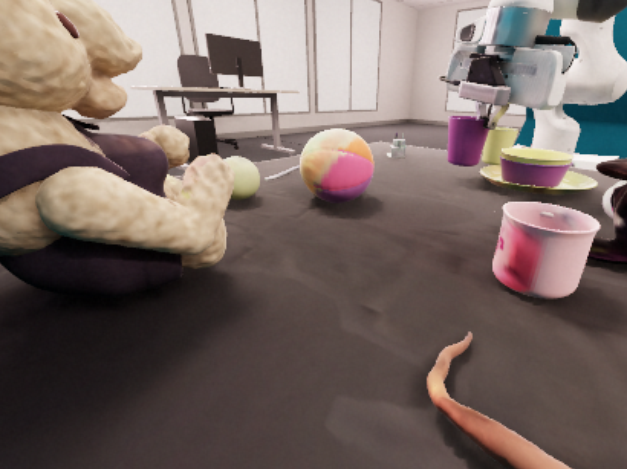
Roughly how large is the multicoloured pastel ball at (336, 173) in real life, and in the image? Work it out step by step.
Actual size ≈ 10.5 cm
Opposite edges: (336, 128), (336, 203)
Size in the image = 203 - 128 = 75 px
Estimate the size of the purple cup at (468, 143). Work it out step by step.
Actual size ≈ 8.8 cm
Opposite edges: (468, 116), (468, 166)
Size in the image = 166 - 116 = 50 px
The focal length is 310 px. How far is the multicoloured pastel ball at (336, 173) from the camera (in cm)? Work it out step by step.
Distance = focal length × actual size / size in the image = 310 × 10.5 / 75 = 43.4 cm
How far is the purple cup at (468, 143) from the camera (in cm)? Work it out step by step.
Distance = focal length × actual size / size in the image = 310 × 8.8 / 50 = 54.6 cm
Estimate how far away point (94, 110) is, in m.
0.217
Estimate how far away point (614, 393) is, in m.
0.173
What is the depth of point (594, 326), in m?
0.224
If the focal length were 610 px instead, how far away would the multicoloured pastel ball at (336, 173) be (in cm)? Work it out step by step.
Distance = focal length × actual size / size in the image = 610 × 10.5 / 75 = 85.4 cm
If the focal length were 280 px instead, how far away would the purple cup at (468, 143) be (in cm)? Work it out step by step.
Distance = focal length × actual size / size in the image = 280 × 8.8 / 50 = 49.3 cm
